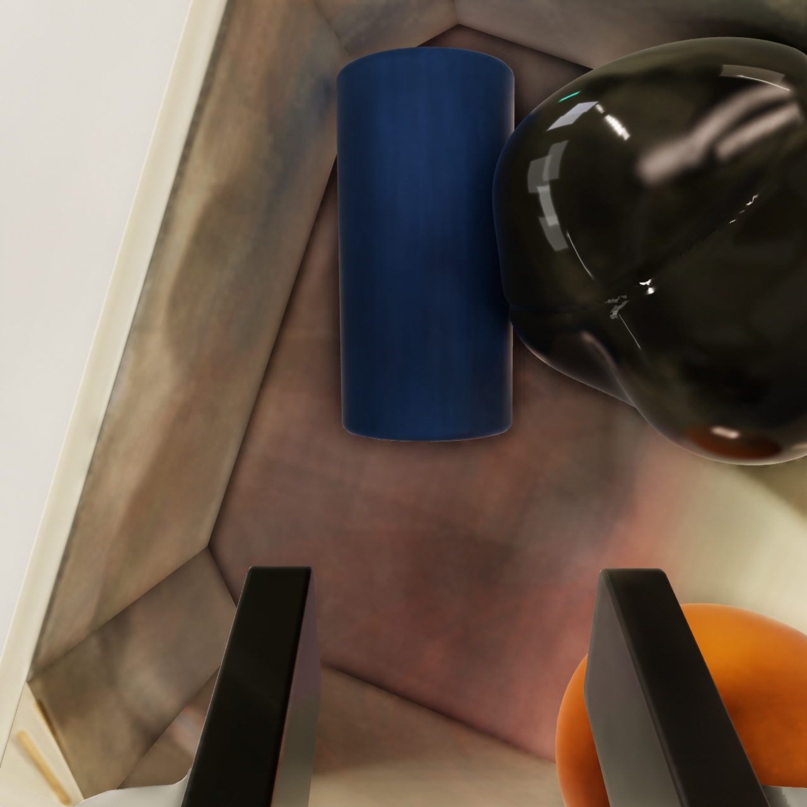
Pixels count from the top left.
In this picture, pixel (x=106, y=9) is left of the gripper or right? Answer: left
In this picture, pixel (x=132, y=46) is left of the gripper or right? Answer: left
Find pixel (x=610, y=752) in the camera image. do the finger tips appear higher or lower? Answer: The finger tips are higher in the camera image.
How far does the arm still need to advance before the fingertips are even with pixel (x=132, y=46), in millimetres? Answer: About 100 mm.
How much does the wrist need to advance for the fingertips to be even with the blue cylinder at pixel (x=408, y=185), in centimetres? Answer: Around 4.4 cm to go.
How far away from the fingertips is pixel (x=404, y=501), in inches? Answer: 2.2 in away.
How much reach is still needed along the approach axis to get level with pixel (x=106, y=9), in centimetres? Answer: 10.3 cm along the approach axis.
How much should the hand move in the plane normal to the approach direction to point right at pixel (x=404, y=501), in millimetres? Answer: Aligning the claw with pixel (x=404, y=501) in the tool frame takes 5 mm left and 19 mm down.
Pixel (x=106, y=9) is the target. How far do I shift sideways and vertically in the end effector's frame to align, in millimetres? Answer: The gripper should go 65 mm left and 65 mm up.
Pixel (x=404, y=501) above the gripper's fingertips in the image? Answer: Yes.
